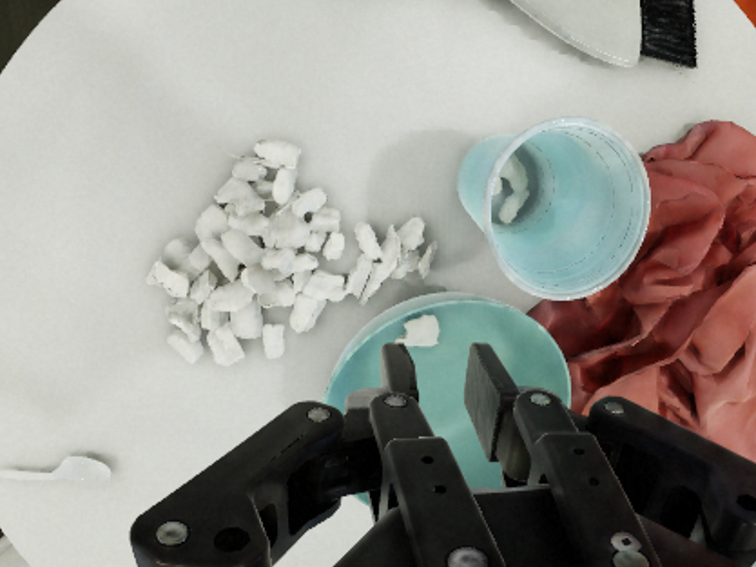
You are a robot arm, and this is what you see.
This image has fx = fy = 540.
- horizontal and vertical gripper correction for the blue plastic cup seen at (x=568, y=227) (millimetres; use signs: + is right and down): (114, -19)
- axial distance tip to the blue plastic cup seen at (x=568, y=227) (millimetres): 154
